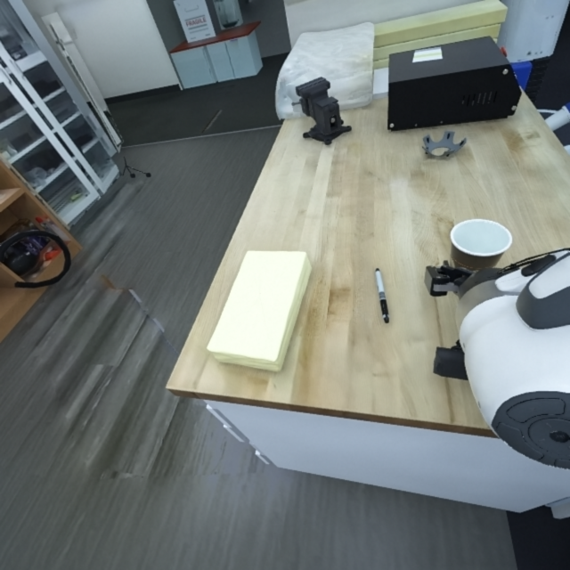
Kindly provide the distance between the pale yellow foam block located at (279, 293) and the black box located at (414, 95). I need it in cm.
75.9 cm
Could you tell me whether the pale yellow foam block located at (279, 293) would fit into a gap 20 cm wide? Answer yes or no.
yes
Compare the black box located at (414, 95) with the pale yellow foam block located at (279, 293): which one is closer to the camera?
the pale yellow foam block
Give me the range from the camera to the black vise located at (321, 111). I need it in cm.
99.6 cm
